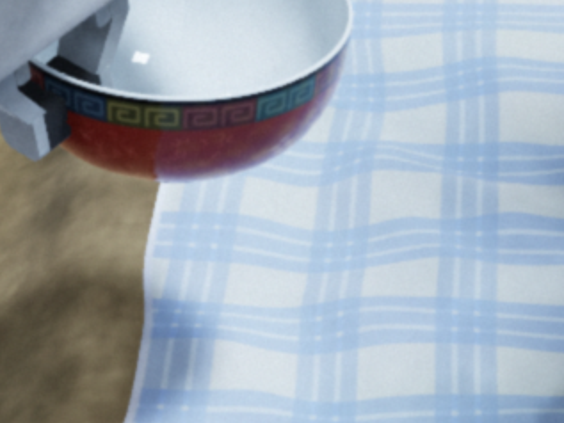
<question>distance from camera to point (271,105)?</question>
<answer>827 millimeters.</answer>
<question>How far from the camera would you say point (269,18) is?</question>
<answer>907 millimeters.</answer>
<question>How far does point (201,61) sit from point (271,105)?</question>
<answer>90 millimeters.</answer>
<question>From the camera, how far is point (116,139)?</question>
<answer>827 millimeters.</answer>
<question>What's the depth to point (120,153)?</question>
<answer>832 millimeters.</answer>
